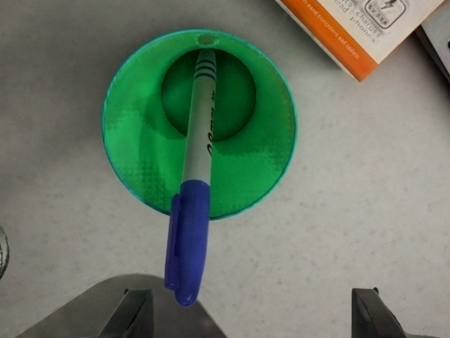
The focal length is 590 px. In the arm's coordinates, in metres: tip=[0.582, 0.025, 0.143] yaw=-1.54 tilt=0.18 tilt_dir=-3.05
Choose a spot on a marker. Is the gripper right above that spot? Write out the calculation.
Marker: at (201, 92)
Spot straight below the gripper: (244, 163)
Gap right in the image ~ -0.020 m
Gap up in the image ~ 0.045 m
Image right, in the arm's axes = (cos(yaw), sin(yaw)) = (cos(-1.54), sin(-1.54)) = (0.031, -1.000)
Image up, in the arm's axes = (-sin(yaw), cos(yaw)) = (1.000, 0.031)
Move = gap right * image right + gap up * image up = -0.020 * (0.031, -1.000) + 0.045 * (1.000, 0.031) = (0.044, 0.021) m
Target = tip + move = (0.582, 0.025) + (0.044, 0.021) = (0.626, 0.046) m
Length of the move = sqrt(0.044**2 + 0.021**2) = 0.049 m
Lined up (within 0.02 m)? 0.049 >= 0.02, so no
